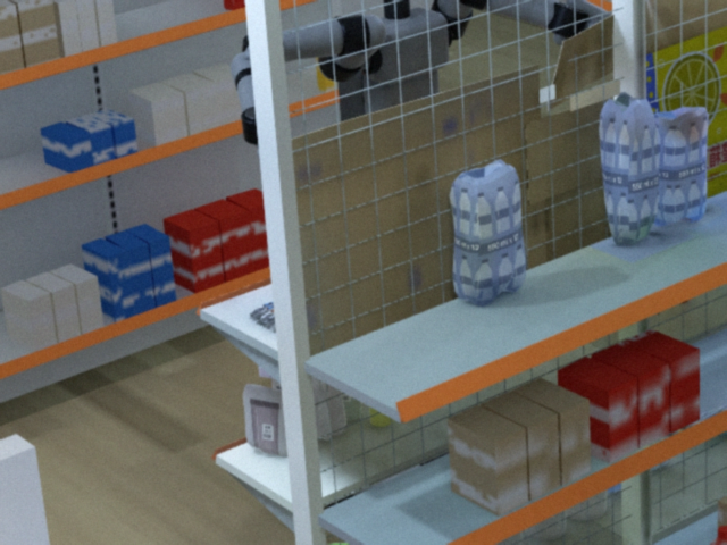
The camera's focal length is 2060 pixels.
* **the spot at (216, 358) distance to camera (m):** 6.05
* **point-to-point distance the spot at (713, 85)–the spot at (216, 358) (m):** 2.08
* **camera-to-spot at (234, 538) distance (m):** 5.11
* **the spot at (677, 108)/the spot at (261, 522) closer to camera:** spot at (677, 108)
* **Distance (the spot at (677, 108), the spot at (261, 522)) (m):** 1.55
